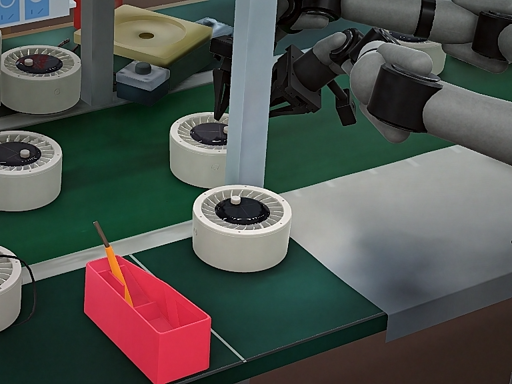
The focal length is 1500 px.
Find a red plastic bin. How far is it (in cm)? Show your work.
Location: (173, 326)
Edges: (117, 345), (173, 289)
Apparent size = sqrt((173 - 117)^2 + (345 - 289)^2) = 79 px
Actual size ≈ 10.4 cm
Depth = focal length * actual size / apparent size = 1500 * 10.4 / 79 = 197.5 cm
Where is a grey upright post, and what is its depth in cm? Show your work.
Location: (250, 96)
Edges: (230, 91), (270, 94)
Apparent size = sqrt((270 - 230)^2 + (94 - 91)^2) = 40 px
Actual size ≈ 5.9 cm
Depth = focal length * actual size / apparent size = 1500 * 5.9 / 40 = 221.2 cm
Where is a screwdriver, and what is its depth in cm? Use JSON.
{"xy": [112, 259], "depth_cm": 197.1}
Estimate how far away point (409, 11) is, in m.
2.32
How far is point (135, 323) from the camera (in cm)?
190.0
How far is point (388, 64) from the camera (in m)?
1.86
